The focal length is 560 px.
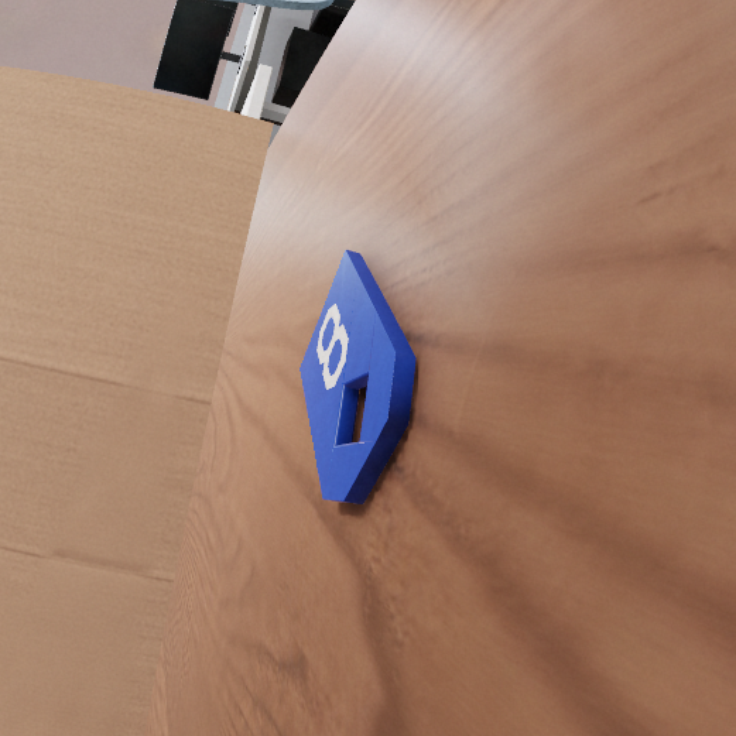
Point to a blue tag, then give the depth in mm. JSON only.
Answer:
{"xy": [370, 343], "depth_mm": 129}

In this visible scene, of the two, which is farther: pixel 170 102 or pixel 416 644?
pixel 170 102

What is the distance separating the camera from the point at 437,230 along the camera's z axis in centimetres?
12.2

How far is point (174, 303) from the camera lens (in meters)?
0.438

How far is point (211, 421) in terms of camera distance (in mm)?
422

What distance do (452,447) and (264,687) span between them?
114 mm

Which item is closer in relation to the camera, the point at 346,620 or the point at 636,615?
the point at 636,615

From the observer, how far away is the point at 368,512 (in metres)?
0.123

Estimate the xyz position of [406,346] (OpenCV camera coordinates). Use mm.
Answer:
(8, -5, 120)

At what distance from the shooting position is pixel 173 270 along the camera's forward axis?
43.8 cm

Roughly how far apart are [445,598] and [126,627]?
0.449 m

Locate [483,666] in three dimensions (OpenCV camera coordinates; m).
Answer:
(0.019, 0.042, 0.072)

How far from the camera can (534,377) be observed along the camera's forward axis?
8.1 centimetres

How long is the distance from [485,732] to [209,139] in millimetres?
491

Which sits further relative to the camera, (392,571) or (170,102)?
(170,102)

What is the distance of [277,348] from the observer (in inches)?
9.88

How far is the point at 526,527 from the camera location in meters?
0.074

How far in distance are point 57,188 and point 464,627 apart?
0.463 metres
